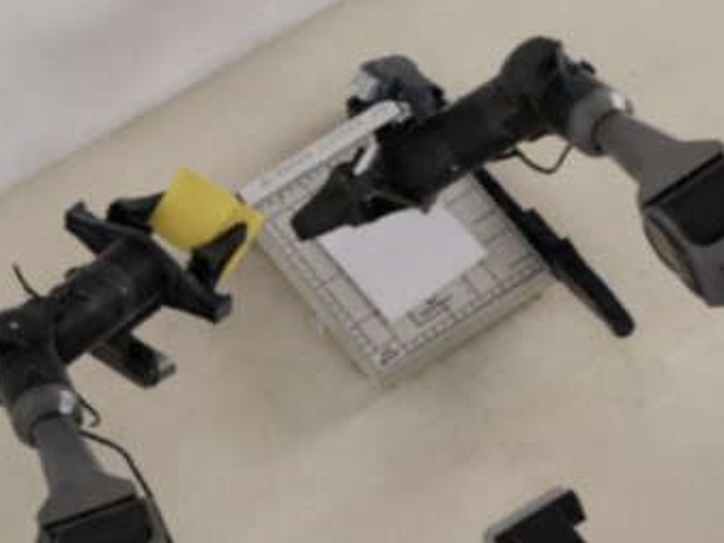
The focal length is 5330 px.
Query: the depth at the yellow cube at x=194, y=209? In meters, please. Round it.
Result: 4.4m
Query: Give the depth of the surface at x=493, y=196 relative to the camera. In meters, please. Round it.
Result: 4.5m
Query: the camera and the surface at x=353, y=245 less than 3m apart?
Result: no
